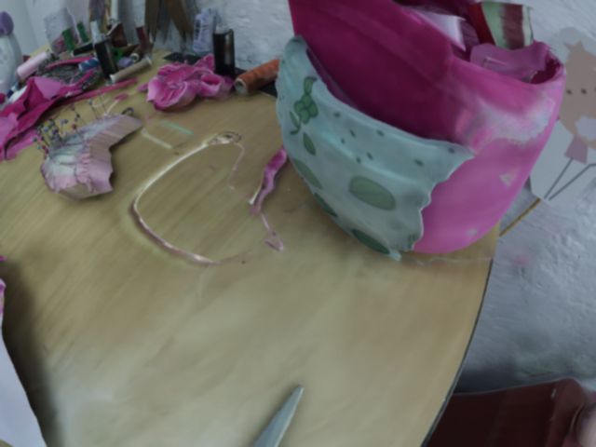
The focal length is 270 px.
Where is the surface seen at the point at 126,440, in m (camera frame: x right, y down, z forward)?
(-0.088, 0.110, 0.087)

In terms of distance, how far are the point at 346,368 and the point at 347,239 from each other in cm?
7.3

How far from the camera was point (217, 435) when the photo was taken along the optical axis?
97mm

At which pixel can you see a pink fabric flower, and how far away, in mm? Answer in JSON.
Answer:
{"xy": [174, 79], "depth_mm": 217}

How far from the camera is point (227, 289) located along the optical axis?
0.452 ft

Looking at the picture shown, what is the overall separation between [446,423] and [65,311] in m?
0.630

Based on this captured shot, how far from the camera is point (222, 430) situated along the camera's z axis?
0.325ft

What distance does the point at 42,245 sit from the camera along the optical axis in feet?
0.447

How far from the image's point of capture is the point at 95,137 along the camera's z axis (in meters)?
0.172

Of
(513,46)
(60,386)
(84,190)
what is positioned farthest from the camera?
(84,190)

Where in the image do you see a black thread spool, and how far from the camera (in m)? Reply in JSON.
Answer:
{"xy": [107, 62], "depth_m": 0.223}

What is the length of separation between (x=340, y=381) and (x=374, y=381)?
0.059ft

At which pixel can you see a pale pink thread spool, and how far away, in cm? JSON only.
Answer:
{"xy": [43, 55], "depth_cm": 21.9}

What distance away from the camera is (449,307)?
139 mm

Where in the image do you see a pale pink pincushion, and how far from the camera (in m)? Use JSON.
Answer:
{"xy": [86, 148], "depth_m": 0.164}

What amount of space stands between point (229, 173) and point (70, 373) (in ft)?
0.545

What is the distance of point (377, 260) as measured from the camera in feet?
0.502

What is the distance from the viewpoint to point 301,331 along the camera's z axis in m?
0.129

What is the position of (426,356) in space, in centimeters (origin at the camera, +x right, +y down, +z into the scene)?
(7.0, 7.2, 12.4)

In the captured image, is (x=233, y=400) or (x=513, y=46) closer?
(x=513, y=46)

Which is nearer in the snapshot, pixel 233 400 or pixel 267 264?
pixel 233 400
